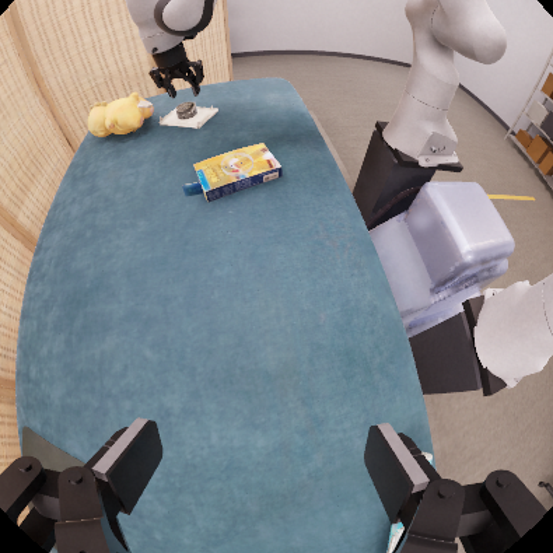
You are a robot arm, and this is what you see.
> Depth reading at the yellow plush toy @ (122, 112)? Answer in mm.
About 464 mm
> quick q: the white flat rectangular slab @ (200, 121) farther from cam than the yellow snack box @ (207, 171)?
Yep
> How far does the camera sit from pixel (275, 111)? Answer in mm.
About 579 mm
